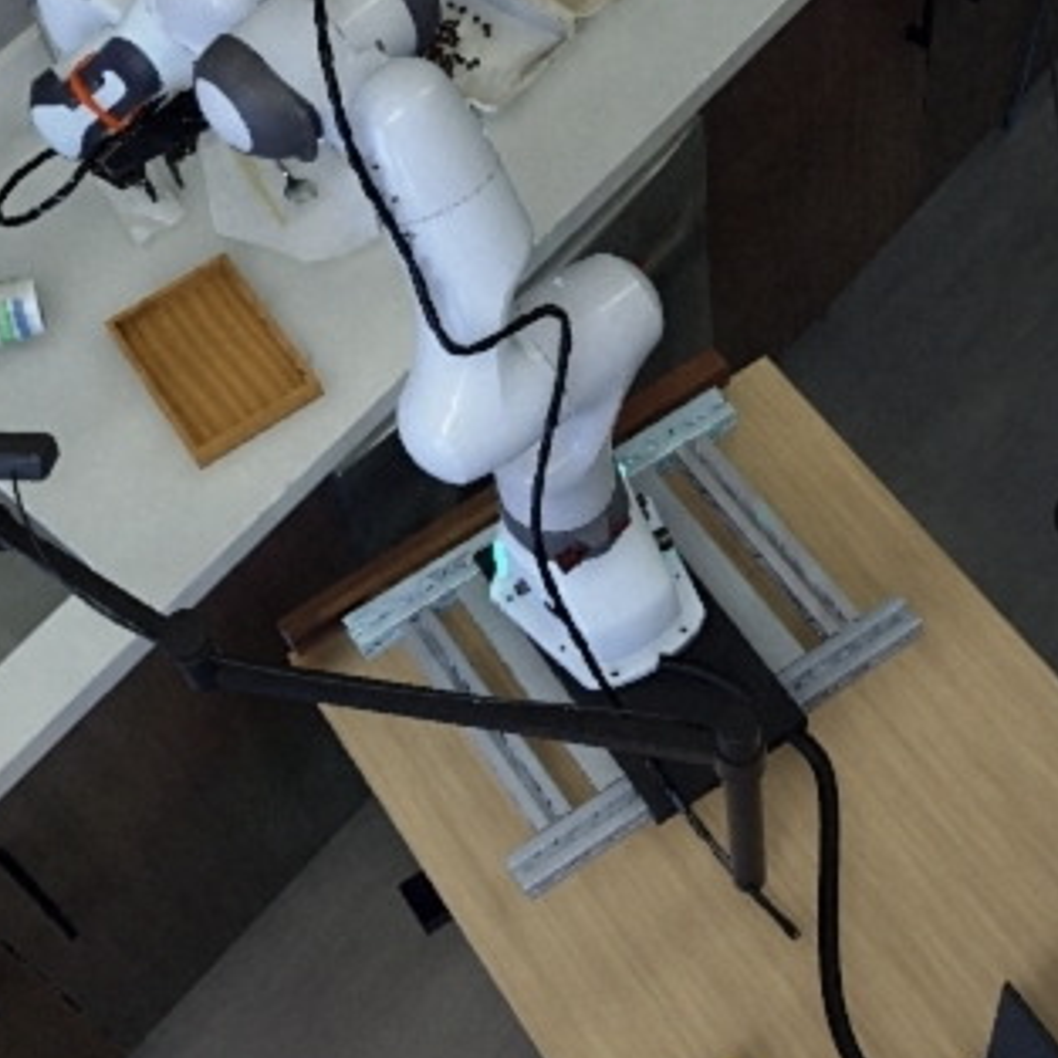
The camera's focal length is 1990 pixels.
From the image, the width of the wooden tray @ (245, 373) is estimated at 0.13 m.
